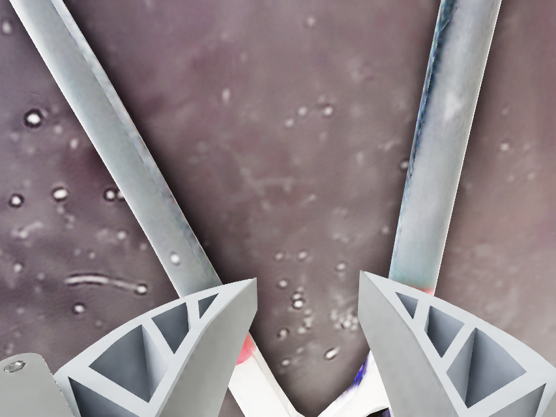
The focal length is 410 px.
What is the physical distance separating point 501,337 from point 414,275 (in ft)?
0.116

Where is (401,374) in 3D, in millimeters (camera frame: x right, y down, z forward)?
(26, 35, 86)

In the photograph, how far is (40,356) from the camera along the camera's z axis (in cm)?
6.5

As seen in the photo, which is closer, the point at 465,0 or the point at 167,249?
the point at 465,0

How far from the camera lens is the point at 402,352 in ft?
0.280

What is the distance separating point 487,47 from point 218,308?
8.9 cm

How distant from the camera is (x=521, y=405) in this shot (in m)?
0.064

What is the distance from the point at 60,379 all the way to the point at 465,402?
0.081 metres

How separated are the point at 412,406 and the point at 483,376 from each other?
0.053 ft

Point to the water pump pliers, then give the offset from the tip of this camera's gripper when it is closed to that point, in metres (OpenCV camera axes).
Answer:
(442, 122), offset (0.033, -0.047, -0.023)

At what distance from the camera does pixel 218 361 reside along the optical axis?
9.3 centimetres

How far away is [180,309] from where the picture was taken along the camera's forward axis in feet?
0.327

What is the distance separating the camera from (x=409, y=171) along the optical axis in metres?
0.110

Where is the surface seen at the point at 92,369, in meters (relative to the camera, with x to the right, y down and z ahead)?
(-0.033, 0.028, 0.073)

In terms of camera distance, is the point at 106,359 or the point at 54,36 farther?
the point at 54,36

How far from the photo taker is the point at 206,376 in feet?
0.279

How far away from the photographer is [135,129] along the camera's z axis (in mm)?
112
